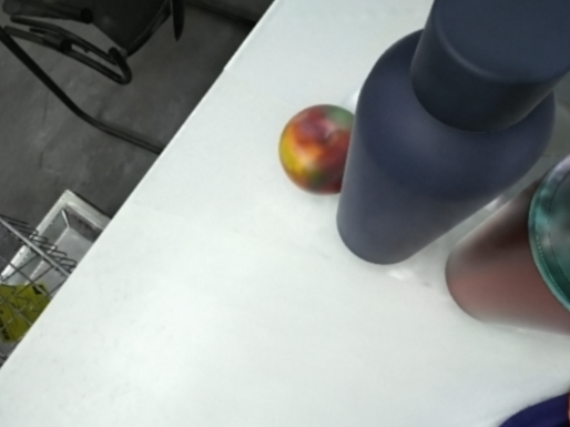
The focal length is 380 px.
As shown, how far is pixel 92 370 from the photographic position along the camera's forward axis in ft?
0.985

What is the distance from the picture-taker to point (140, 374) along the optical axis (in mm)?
297

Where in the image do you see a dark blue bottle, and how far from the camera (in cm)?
[474, 67], 10.0 cm

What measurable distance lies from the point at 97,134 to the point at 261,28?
47.08 inches

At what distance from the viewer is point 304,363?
28.9 centimetres

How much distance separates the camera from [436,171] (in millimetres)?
133

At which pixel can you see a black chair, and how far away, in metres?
(100, 0), 0.947 metres

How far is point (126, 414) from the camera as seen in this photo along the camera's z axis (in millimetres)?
290

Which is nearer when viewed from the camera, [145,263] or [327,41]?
[145,263]

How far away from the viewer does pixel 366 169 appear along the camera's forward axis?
0.161 metres

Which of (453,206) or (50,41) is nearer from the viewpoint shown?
(453,206)

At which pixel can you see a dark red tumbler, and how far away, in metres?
(492, 255), 0.202 metres

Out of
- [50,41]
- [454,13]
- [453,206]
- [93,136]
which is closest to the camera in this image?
[454,13]

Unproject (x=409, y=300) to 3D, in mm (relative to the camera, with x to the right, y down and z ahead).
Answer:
(96, 67, 296)

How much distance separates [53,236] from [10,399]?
0.854 metres

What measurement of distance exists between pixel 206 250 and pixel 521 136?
0.807 ft

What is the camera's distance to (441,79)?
0.111 metres

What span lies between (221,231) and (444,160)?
0.733 feet

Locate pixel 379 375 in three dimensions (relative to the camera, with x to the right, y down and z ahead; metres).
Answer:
(0.070, 0.120, 0.283)

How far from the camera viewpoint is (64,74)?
1.454m
